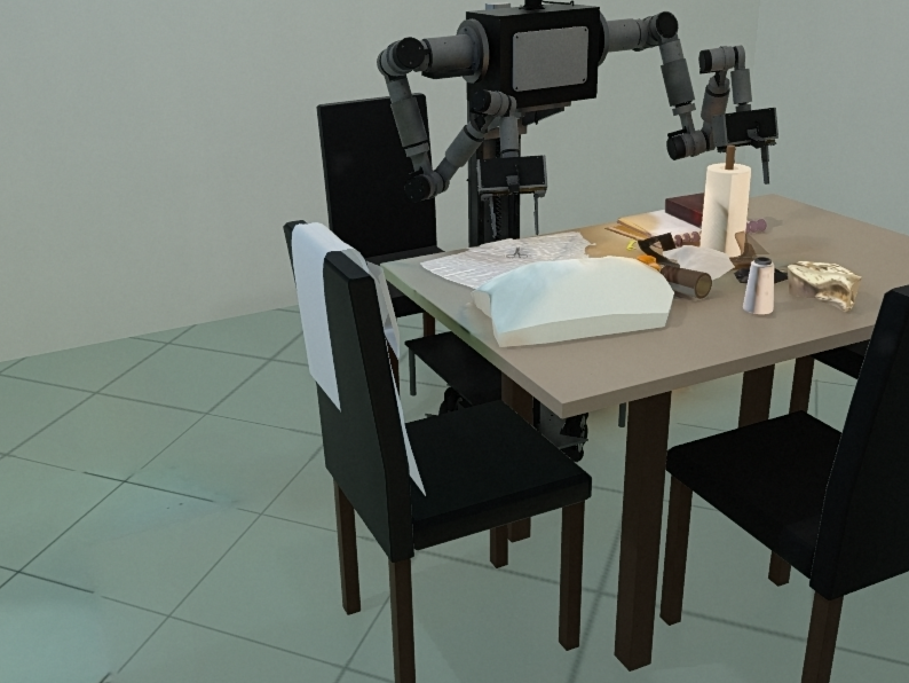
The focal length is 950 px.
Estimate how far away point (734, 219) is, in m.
2.152
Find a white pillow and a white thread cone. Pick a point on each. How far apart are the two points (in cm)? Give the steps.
White pillow: pixel (609, 297), depth ≈ 187.6 cm
White thread cone: pixel (760, 281), depth ≈ 189.3 cm
Gap across the image ≈ 30.7 cm
Depth gap = 189.3 - 187.6 = 1.7 cm
Distance = √(gap across the image² + depth gap²) = √(30.7² + 1.7²) = 30.7 cm
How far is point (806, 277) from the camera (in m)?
1.976
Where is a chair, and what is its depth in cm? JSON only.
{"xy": [813, 499], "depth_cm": 186.4}
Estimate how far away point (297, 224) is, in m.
1.937
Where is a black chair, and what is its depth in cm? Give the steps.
Location: (495, 465)
Edge pixels: (333, 484), (566, 455)
Size in the image = √((566 - 333)² + (484 - 455)²) = 235 px
Actual size ≈ 51.2 cm
Depth = focal length · actual size / size in the image = 950 · 51.2 / 235 = 207.0 cm
